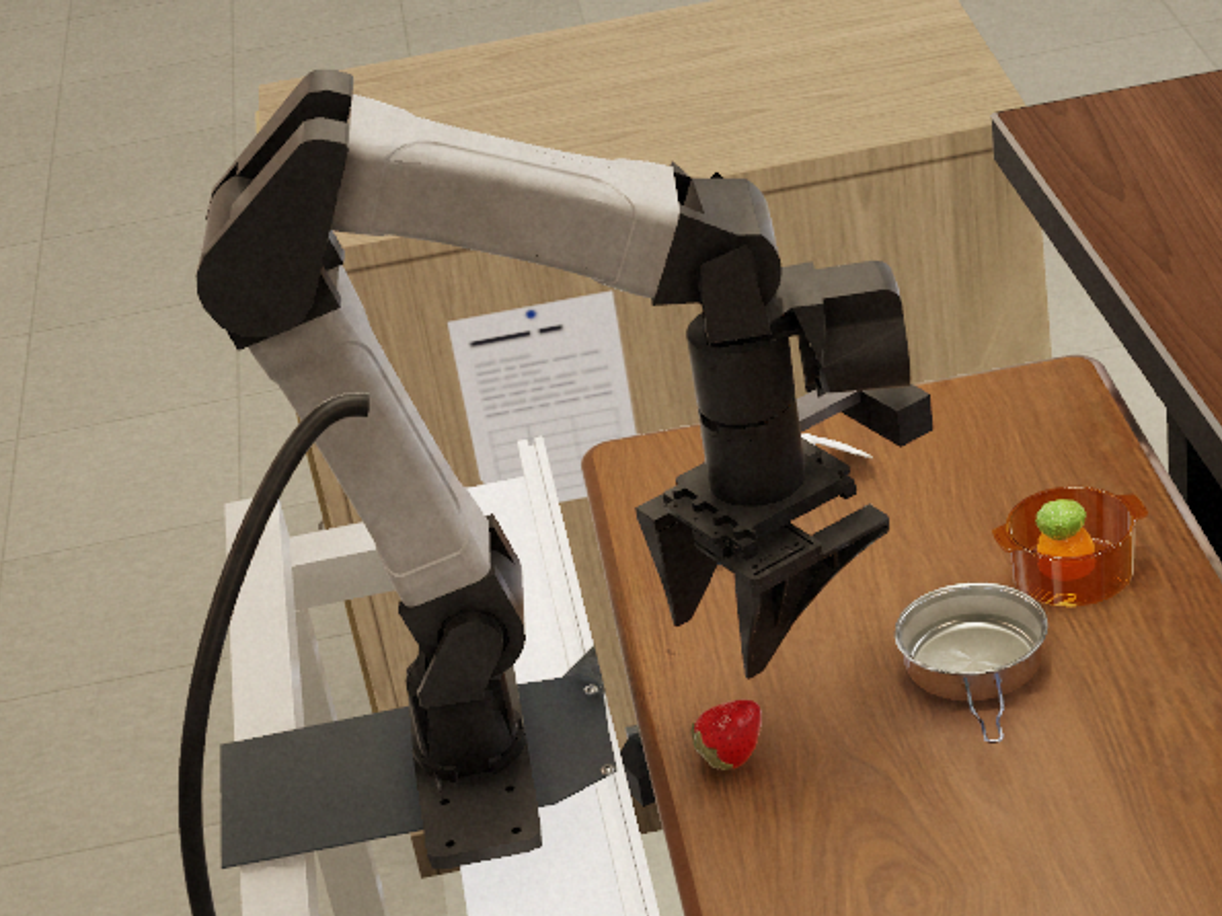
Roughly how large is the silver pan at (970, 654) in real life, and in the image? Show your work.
True size: about 9.5 cm
Edges: (899, 614), (1029, 679)
Size in pixels = sqrt((1029 - 899)^2 + (679 - 614)^2) = 145 px
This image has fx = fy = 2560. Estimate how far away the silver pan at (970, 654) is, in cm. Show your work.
Depth = focal length * true size / size in pixels = 2560 * 9.5 / 145 = 167.7 cm
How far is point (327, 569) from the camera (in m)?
1.894
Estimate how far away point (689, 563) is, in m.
1.549
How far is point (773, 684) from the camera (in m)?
1.643
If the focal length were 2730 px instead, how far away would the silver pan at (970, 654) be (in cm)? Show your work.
Depth = focal length * true size / size in pixels = 2730 * 9.5 / 145 = 178.9 cm
